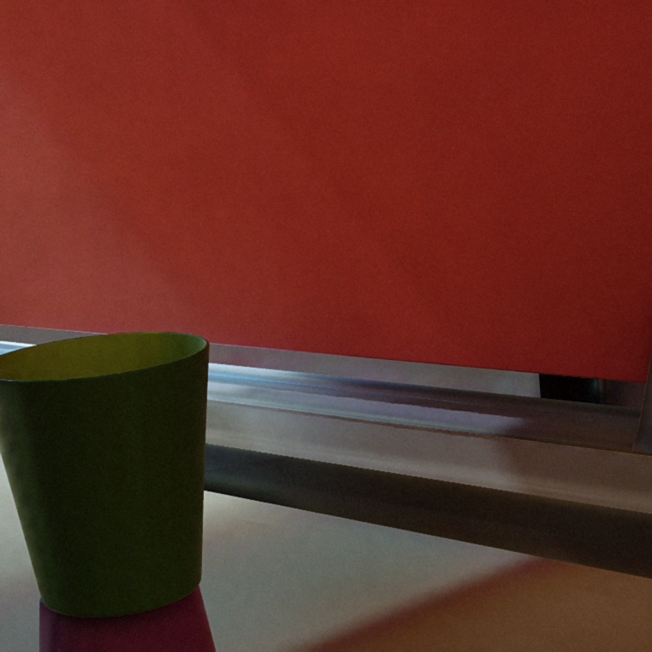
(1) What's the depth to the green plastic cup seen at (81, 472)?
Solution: 0.497 m
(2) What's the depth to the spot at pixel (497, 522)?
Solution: 0.828 m
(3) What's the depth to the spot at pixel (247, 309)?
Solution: 0.981 m
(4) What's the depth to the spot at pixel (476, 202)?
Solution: 0.838 m
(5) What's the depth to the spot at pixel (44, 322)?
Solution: 1.134 m
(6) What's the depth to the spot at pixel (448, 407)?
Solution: 0.890 m
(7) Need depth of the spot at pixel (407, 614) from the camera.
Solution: 0.722 m
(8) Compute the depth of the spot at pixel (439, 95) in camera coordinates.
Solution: 0.842 m
